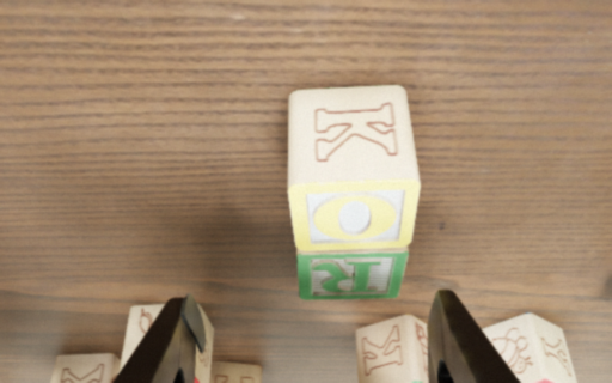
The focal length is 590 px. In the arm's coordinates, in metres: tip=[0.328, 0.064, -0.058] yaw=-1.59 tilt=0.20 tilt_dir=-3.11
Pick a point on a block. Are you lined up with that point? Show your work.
Block: pixel (368, 156)
Where the gripper would land: (308, 222)
Error right in the picture ≈ 0.014 m
Error up in the picture ≈ 0.016 m
Picture right, in the arm's axes = (cos(yaw), sin(yaw)) = (cos(-1.59), sin(-1.59)) = (-0.019, -1.000)
Picture up, in the arm's axes = (-sin(yaw), cos(yaw)) = (1.000, -0.019)
Move = error right × picture right + error up × picture up = 0.014 × (-0.019, -1.000) + 0.016 × (1.000, -0.019) = (0.016, -0.014) m
Goal = tip + move = (0.328, 0.064) + (0.016, -0.014) = (0.344, 0.050) m
Distance to move = √(0.016² + (-0.014)²) = 0.021 m
Lined up (within 0.02 m)? 0.021 ≥ 0.02, so no
